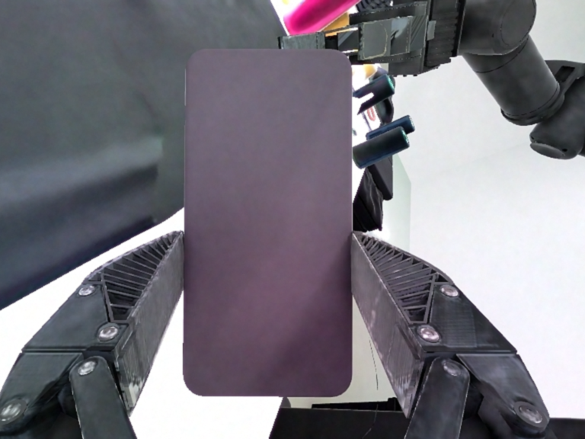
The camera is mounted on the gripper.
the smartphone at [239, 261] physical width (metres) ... 0.08
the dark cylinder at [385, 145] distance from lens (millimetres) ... 659
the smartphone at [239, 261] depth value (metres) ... 0.14
